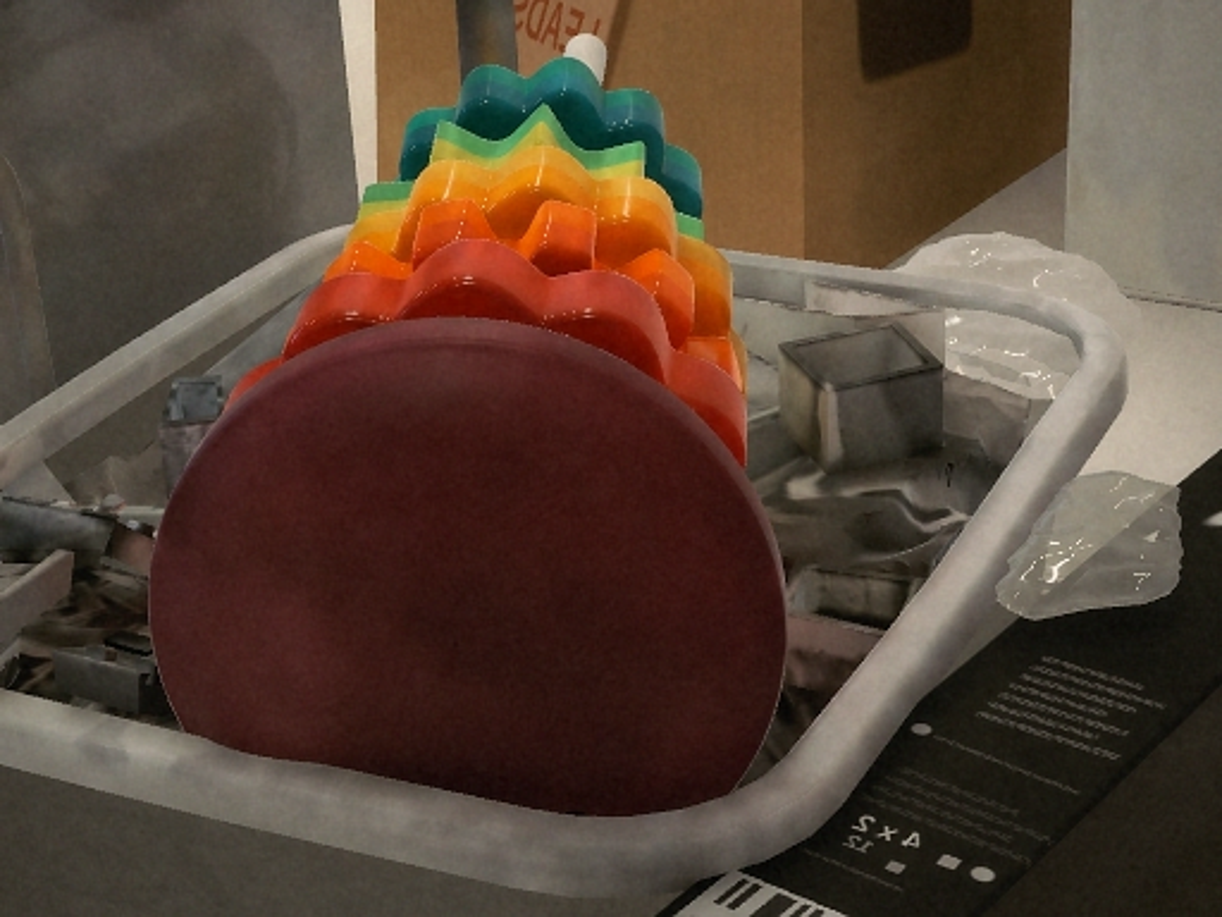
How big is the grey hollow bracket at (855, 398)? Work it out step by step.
Real size ≈ 5.3 cm
Edges: (781, 413), (942, 381)
Size in the image = √((942 − 781)² + (413 − 381)²) = 164 px
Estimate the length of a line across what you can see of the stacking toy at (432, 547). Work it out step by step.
Real size ≈ 14.8 cm
Edges: (169, 497), (787, 616)
Size in the image = √((787 − 169)² + (616 − 497)²) = 629 px
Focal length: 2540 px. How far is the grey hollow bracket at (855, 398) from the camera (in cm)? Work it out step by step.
Depth = focal length × real size / size in the image = 2540 × 5.3 / 164 = 82.1 cm
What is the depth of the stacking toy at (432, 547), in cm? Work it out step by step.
Depth = focal length × real size / size in the image = 2540 × 14.8 / 629 = 59.8 cm
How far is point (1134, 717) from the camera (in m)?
0.639
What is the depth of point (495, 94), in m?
0.761
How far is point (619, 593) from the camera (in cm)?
58.4
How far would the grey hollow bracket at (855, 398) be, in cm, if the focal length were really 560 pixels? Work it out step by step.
Depth = focal length × real size / size in the image = 560 × 5.3 / 164 = 18.1 cm
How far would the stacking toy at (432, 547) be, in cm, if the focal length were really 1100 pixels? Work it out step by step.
Depth = focal length × real size / size in the image = 1100 × 14.8 / 629 = 25.9 cm
